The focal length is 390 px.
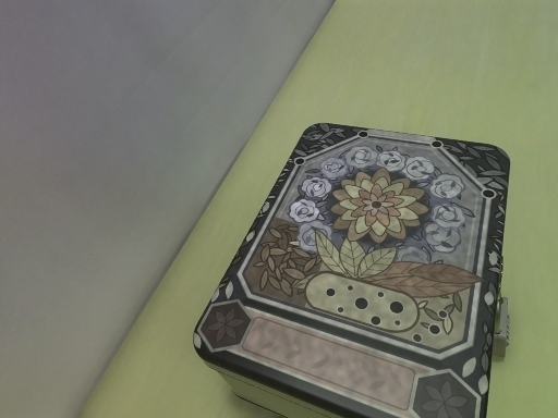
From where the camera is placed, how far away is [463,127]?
0.34 metres

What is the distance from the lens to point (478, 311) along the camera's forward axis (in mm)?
170

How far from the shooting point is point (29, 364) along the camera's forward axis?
0.678 feet

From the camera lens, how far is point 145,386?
9.55 inches

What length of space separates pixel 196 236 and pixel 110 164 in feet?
0.31

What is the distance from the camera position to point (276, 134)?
379mm

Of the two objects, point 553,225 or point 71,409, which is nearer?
point 71,409

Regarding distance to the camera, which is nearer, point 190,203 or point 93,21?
point 93,21

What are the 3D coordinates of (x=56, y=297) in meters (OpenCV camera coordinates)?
(-0.122, 0.049, 0.216)

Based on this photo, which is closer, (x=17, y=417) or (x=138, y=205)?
(x=17, y=417)

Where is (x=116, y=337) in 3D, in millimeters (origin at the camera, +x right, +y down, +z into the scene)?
(-107, 85, 259)

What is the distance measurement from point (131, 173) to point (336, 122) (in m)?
0.20

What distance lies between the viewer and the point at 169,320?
0.27m

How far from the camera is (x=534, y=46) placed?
0.40m

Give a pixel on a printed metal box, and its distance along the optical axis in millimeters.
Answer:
(416,267), 189 millimeters

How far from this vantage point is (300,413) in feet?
0.63

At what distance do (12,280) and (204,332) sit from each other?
0.325 ft

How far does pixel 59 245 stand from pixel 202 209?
128 millimetres
